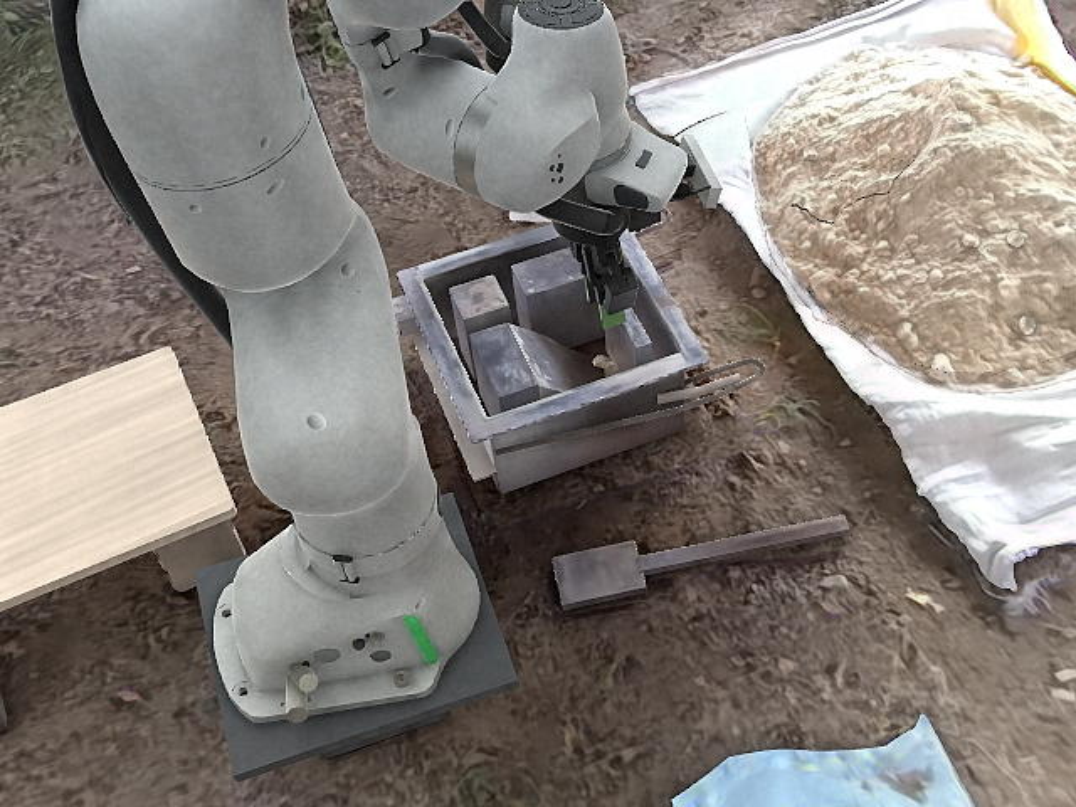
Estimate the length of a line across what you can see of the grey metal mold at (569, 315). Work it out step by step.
Physical size: about 25.4 cm
Endpoints: (538, 227), (618, 452)
Size in the image = sqrt((618 - 538)^2 + (452 - 227)^2) = 239 px
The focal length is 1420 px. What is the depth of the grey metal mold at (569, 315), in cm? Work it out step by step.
Depth = focal length * physical size / size in the image = 1420 * 25.4 / 239 = 150.9 cm
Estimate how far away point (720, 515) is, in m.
1.404
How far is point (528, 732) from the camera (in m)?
1.265
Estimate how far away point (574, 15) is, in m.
1.096
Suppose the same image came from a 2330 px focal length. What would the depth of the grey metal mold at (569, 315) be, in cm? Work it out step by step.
Depth = focal length * physical size / size in the image = 2330 * 25.4 / 239 = 247.6 cm
